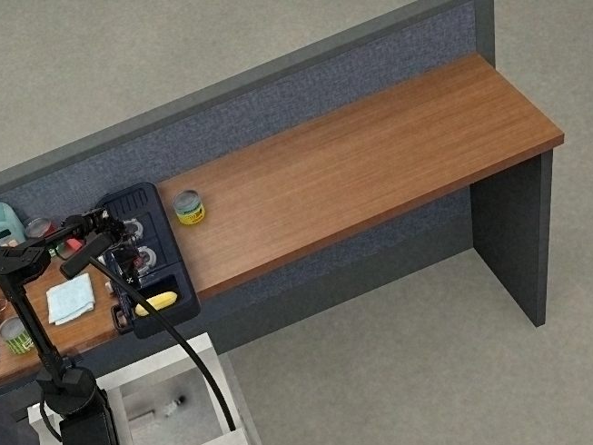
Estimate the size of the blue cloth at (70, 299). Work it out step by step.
Actual span ≈ 10.4 cm
Edges: (49, 309), (92, 290)
Apparent span = √((92 - 49)² + (309 - 290)²) = 47 px
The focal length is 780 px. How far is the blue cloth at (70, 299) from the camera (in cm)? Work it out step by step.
Depth = focal length × actual span / apparent span = 780 × 10.4 / 47 = 172.6 cm
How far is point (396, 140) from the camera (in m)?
1.823
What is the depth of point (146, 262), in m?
1.697
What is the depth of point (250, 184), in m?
1.848
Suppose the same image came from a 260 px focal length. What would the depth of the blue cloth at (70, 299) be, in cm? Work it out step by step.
Depth = focal length × actual span / apparent span = 260 × 10.4 / 47 = 57.5 cm
